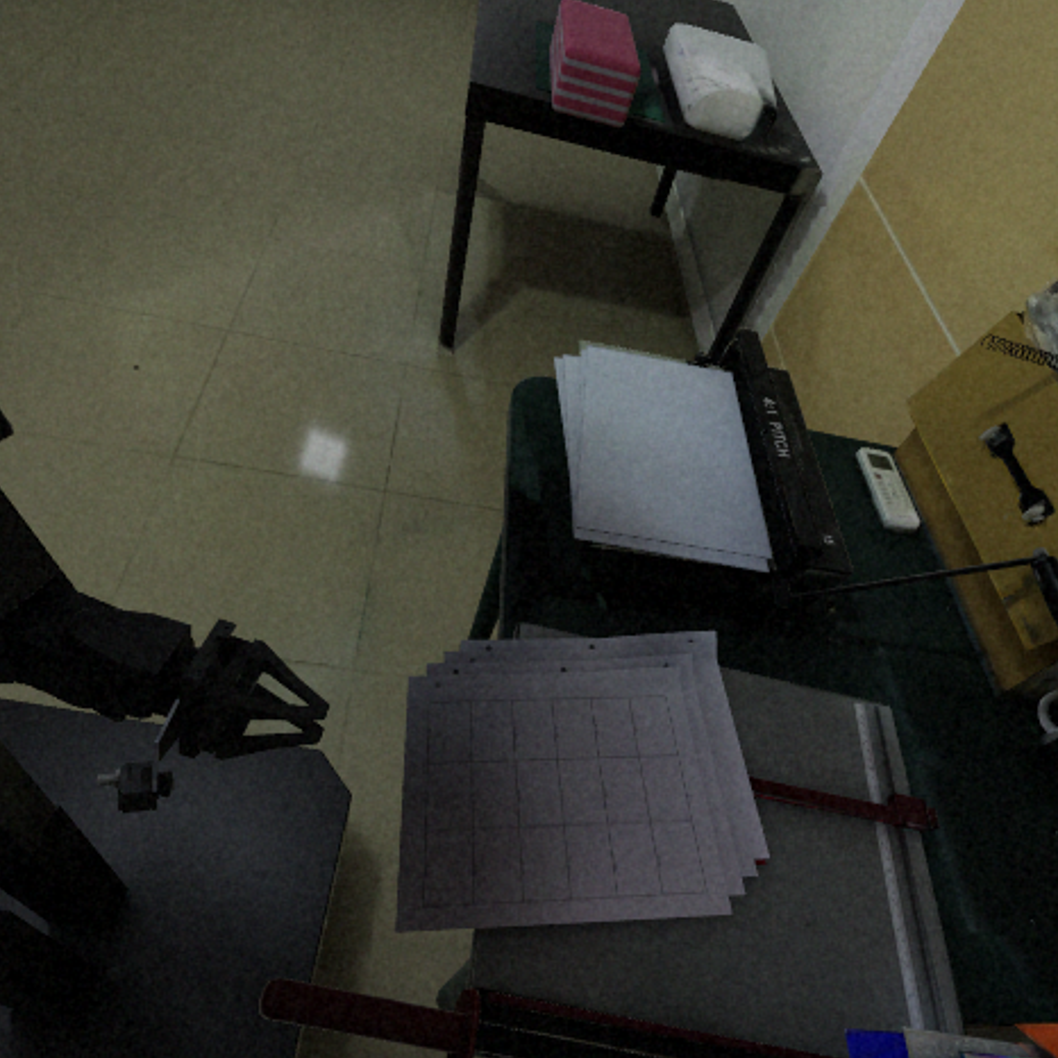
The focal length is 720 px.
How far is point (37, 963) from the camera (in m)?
0.721
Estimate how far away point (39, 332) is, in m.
1.864
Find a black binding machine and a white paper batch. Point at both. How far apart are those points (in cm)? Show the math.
Black binding machine: at (791, 507), depth ≈ 81.6 cm
White paper batch: at (666, 446), depth ≈ 90.1 cm
Gap in the image plane ≈ 14.8 cm
Depth gap = 90.1 - 81.6 = 8.5 cm
Total distance = sqrt(gap in the image plane^2 + depth gap^2) = sqrt(14.8^2 + 8.5^2) = 17.1 cm
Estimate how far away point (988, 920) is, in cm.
70.9
